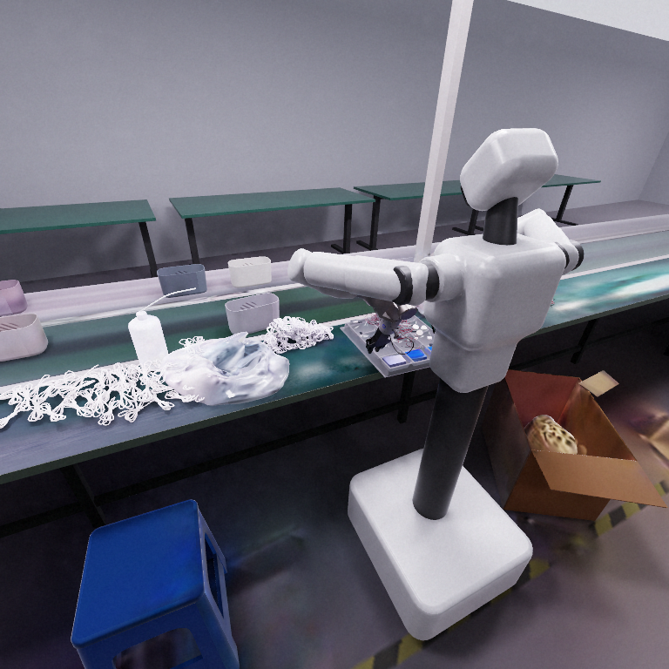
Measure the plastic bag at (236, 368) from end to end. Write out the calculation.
Physical size ≈ 36.5 cm
Endpoints: (168, 384), (285, 357)
Size in pixels = sqrt((285 - 168)^2 + (384 - 357)^2) = 120 px
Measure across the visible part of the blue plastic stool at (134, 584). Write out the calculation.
Physical size ≈ 44.1 cm
Endpoints: (81, 584), (225, 584)
Size in pixels = 225 - 81 = 144 px
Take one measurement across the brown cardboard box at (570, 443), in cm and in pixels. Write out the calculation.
Physical size ≈ 65.1 cm
Endpoints: (558, 375), (584, 519)
Size in pixels = sqrt((584 - 558)^2 + (519 - 375)^2) = 146 px
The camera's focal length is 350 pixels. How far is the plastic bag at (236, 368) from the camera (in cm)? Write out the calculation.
Distance from the camera = focal length * physical size / size in pixels = 350 * 36.5 / 120 = 106.5 cm
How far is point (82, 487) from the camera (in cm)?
133.5
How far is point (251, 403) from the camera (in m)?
1.065
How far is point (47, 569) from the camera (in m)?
1.324
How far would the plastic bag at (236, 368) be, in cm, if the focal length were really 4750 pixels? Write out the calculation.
Distance from the camera = focal length * physical size / size in pixels = 4750 * 36.5 / 120 = 1444.8 cm
